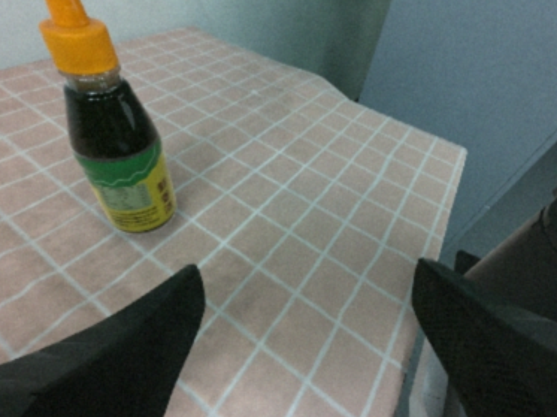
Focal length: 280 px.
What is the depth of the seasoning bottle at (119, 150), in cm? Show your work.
Actual size ≈ 12.7 cm
Edges: (77, 74), (162, 227)
Size in the image = √((162 − 77)² + (227 − 74)²) = 175 px
Depth = focal length × actual size / size in the image = 280 × 12.7 / 175 = 20.3 cm
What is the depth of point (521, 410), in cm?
6.0
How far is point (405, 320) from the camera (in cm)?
22.5
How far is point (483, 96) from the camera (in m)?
0.653
